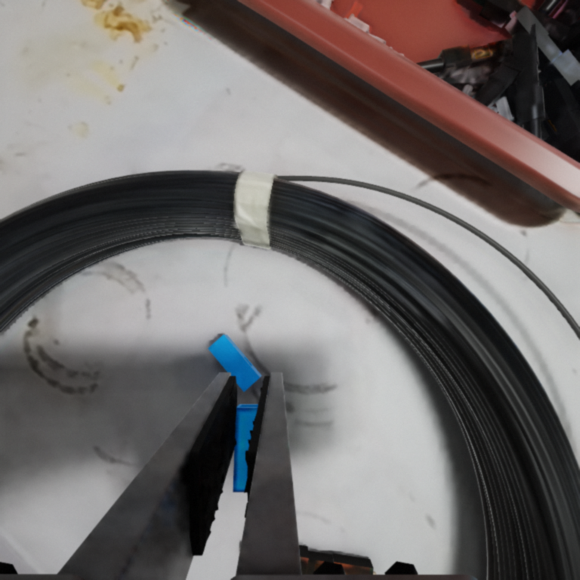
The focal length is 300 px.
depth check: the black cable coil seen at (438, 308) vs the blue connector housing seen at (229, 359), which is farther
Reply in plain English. The blue connector housing, by depth.
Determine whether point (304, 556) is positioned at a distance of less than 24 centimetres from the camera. Yes
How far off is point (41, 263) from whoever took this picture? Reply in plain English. About 12.9 centimetres from the camera.
